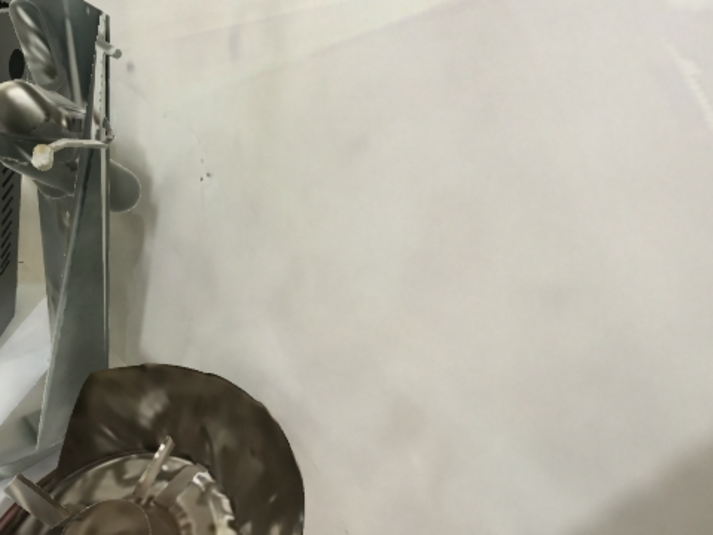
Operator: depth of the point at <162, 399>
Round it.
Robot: 8 inches
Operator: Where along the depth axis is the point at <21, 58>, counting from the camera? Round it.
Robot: 9 inches
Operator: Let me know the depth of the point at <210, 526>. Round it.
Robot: 8 inches
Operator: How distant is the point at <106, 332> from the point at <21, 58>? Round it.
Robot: 8 inches
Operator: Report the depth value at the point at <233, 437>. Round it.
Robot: 9 inches
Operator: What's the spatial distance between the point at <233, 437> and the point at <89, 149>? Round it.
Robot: 7 inches
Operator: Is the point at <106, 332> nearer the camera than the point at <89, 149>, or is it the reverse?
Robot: The point at <89, 149>
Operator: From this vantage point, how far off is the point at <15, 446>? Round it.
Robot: 9 inches
